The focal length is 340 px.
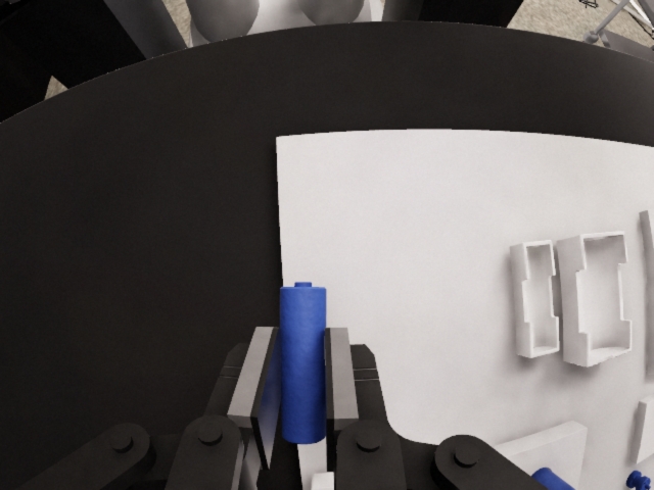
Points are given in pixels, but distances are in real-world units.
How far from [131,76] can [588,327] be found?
31.3 centimetres

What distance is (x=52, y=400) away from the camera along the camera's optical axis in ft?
0.48

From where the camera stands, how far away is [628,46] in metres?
0.90

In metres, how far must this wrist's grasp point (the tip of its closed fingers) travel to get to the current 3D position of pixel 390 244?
0.08

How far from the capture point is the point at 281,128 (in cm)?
16.8

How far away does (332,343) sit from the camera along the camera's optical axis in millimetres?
88

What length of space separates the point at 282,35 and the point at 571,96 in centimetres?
19.4

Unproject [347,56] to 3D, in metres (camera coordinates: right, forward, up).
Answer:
(0.012, 0.174, 0.108)

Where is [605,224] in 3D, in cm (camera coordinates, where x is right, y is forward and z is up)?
(16.7, 15.5, 1.3)

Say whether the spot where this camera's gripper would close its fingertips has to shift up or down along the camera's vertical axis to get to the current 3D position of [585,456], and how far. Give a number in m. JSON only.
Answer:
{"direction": "down", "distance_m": 0.095}

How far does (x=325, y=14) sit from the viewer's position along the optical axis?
1.314ft

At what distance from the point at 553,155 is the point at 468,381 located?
133mm

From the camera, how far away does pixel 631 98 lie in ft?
0.57

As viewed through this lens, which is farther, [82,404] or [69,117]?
[69,117]

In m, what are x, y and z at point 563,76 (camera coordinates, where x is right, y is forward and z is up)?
(0.164, 0.175, 0.117)

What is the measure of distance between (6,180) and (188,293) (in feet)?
0.59

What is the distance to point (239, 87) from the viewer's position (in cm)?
17.2

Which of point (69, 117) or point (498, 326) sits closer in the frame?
point (498, 326)

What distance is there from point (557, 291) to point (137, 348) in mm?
224

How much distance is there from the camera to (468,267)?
0.15 metres

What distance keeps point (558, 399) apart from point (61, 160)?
1.081 ft

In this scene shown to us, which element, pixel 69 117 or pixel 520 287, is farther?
pixel 69 117

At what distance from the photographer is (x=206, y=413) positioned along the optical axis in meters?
0.07

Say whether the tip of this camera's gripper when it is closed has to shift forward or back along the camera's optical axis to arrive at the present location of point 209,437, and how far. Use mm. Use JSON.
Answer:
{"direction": "back", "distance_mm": 41}

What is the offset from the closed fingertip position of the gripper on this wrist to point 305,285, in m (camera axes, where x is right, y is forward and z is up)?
(0.001, 0.006, 0.023)
